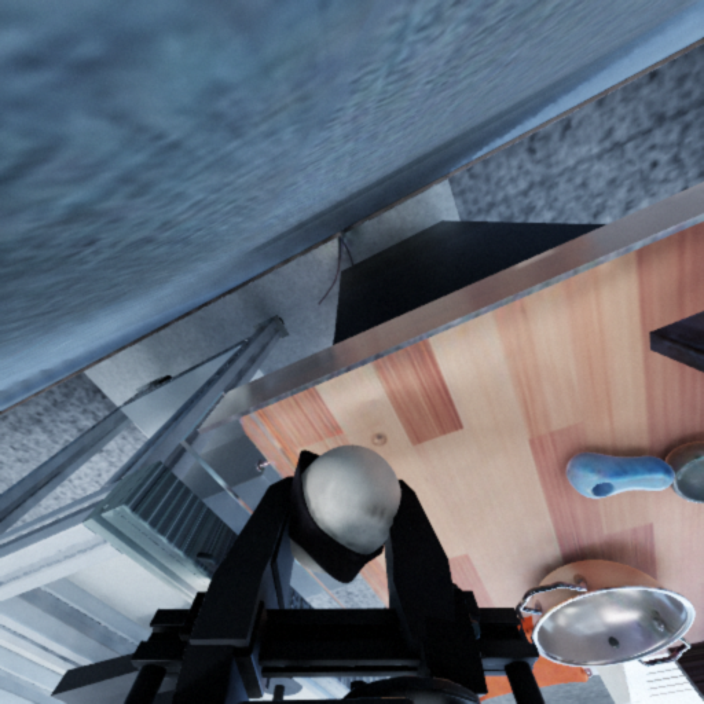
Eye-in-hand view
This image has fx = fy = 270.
What is the remaining forward travel for the fingers to reach the silver metal wok at pixel 607,631?
a) 0.053 metres
b) 0.028 metres
Answer: b
Please report the left/right offset of the silver metal wok at pixel 607,631 from the gripper.
a) 0.198 metres right
b) 0.198 metres left
Answer: a
